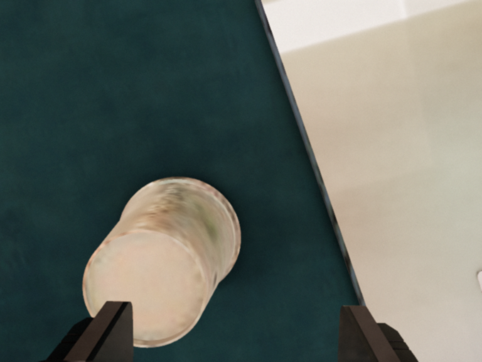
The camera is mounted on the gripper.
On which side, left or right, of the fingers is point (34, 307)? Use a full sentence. With respect to the fingers, point (34, 307) is located on the left.
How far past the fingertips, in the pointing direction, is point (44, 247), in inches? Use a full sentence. Along the gripper's pointing direction, point (44, 247) lies ahead of the fingertips by 5.9 inches.
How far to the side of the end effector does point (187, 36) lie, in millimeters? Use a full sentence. The left/right displacement of point (187, 36) relative to the tool tip is 29 millimeters to the left.
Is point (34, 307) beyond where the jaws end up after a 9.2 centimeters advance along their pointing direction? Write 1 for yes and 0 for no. 1
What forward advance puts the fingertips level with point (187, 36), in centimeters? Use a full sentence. Along where the gripper points, the separation between its tips and point (187, 36) is 14.6 centimeters.
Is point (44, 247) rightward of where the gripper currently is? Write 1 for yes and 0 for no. 0
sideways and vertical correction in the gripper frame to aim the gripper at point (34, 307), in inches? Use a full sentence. To center point (34, 307) on the tool axis, the gripper moves 5.0 inches to the left and 2.2 inches down.
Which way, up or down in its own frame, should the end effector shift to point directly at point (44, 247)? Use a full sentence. In the end effector's frame, pointing straight at point (44, 247) requires the gripper to move down.
